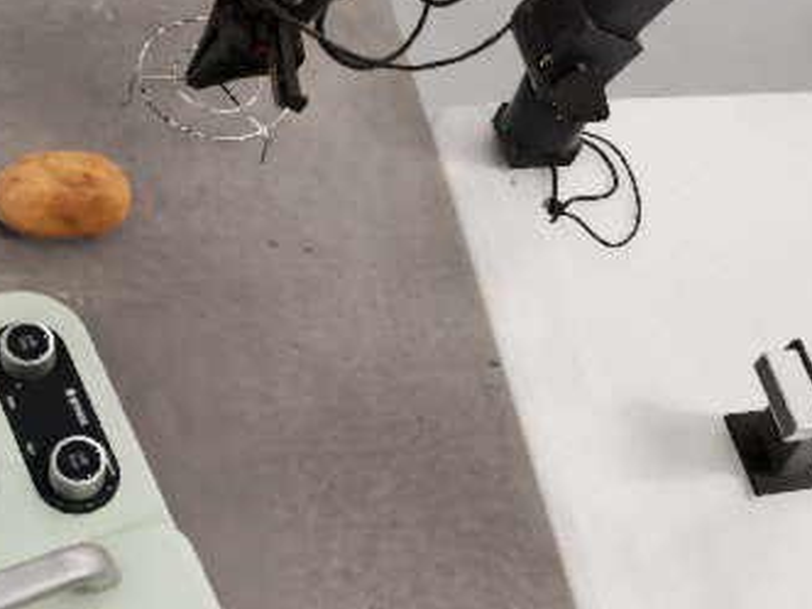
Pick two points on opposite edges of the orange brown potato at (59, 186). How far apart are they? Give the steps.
Actual span ~ 5.9 cm
Opposite edges: (59, 151), (59, 237)
Span in the image = 237 - 151 = 86 px
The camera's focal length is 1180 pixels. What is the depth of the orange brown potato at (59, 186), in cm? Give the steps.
Distance from the camera = focal length * actual span / span in the image = 1180 * 5.9 / 86 = 81.0 cm
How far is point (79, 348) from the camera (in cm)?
74.1
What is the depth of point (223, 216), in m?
0.879
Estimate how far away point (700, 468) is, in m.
0.854
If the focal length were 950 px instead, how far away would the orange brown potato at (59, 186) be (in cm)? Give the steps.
Distance from the camera = focal length * actual span / span in the image = 950 * 5.9 / 86 = 65.2 cm
